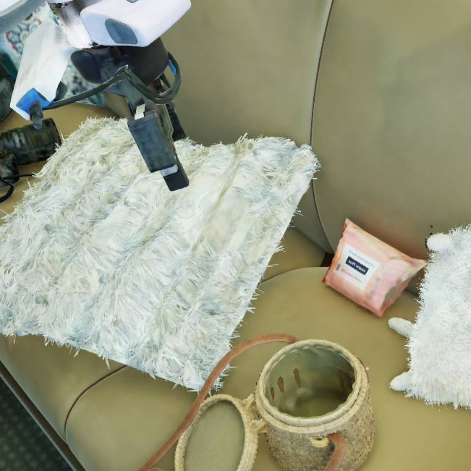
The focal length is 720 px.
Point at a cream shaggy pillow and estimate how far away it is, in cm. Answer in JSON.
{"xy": [136, 237], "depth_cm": 103.3}
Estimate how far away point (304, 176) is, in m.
1.08
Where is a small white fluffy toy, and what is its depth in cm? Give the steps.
Pixel: (466, 344)
Opposite edges: (469, 225), (469, 408)
Size in the image = 408 - 225 = 183 px
Physical size ≈ 22.8 cm
Depth = focal length * physical size / size in the image = 720 * 22.8 / 183 = 89.7 cm
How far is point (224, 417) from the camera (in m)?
0.87
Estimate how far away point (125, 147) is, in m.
1.17
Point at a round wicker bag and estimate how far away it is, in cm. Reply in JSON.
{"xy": [315, 432], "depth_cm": 77.8}
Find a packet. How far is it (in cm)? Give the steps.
Pixel: (355, 265)
Opposite edges: (335, 252), (403, 289)
Size in the image = sqrt((403 - 335)^2 + (289 - 252)^2) = 77 px
Physical size ≈ 11.3 cm
Depth = focal length * physical size / size in the image = 720 * 11.3 / 77 = 105.7 cm
